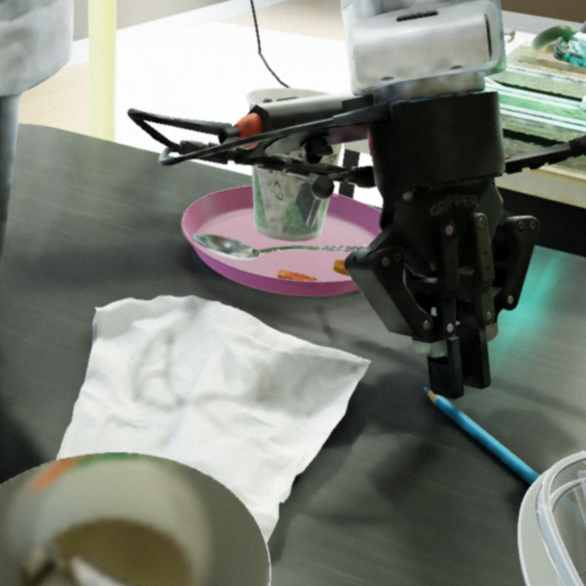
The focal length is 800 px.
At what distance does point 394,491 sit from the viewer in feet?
1.432

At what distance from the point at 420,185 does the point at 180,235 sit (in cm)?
29.3

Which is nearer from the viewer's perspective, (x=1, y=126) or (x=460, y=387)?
(x=1, y=126)

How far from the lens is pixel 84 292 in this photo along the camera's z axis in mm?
583

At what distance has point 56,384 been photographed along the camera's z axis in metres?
0.484

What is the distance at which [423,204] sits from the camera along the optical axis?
454 mm

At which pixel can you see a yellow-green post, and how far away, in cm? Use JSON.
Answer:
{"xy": [100, 61], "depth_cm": 185.7}

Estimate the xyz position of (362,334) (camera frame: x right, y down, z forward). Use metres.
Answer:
(0.049, 0.029, 0.575)

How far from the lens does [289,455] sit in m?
0.426

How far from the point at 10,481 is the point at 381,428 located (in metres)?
0.230

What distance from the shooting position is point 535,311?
63.3 centimetres

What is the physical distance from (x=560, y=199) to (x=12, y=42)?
22.65 inches

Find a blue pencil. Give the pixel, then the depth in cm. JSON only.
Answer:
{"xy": [524, 474], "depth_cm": 45.3}

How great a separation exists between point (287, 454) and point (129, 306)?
0.170m

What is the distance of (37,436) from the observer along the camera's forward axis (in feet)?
1.449

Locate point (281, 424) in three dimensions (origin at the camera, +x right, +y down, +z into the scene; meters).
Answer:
(-0.006, 0.074, 0.452)

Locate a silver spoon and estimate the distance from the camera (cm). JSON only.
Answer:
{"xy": [243, 251], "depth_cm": 65.8}

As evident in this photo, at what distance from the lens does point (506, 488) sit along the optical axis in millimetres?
449

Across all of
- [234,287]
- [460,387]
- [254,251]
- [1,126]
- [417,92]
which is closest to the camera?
[1,126]

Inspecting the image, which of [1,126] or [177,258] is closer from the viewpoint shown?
[1,126]
